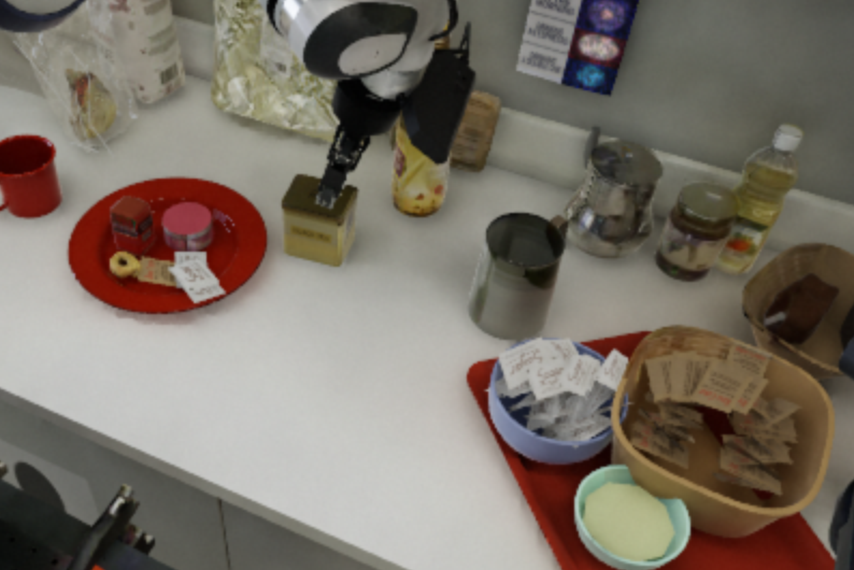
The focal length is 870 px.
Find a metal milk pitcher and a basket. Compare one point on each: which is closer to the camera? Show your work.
Metal milk pitcher: at (525, 246), depth ~ 107.9 cm
Basket: at (788, 401), depth ~ 94.2 cm
Depths: 94.2 < 107.9
Answer: basket
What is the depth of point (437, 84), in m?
0.93
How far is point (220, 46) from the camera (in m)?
1.32
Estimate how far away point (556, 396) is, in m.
0.92
